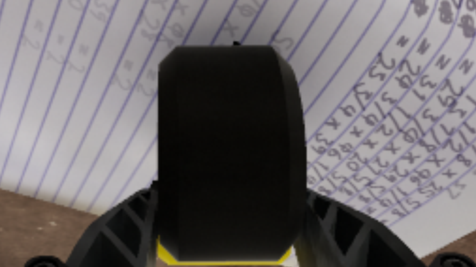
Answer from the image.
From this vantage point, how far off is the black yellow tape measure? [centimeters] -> 13.8 cm
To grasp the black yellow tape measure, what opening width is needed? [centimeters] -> 3.5 cm
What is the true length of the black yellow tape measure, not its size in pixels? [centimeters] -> 5.7 cm
